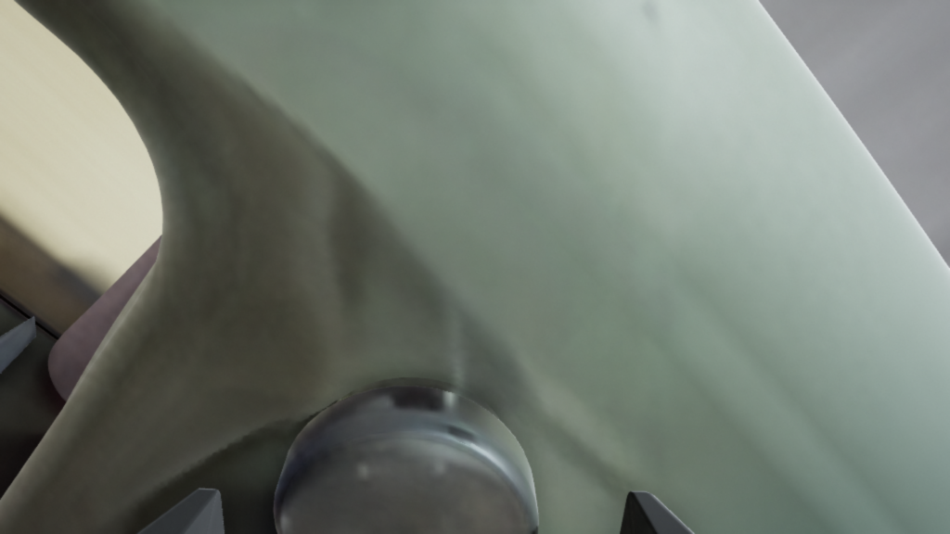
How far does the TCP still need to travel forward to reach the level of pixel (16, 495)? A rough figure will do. Close to 1 inch.
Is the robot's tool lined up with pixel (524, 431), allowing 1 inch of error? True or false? true
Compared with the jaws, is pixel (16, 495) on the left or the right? Pixel (16, 495)? left.
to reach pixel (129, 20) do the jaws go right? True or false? false
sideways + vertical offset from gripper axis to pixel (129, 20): It's 3.4 cm to the left and 6.4 cm up in the gripper's frame.
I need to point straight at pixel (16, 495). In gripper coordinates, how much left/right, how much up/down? In the end effector's frame, pointing the fingers straight at pixel (16, 495) calls for a shift of 7.1 cm to the left and 1.6 cm down.
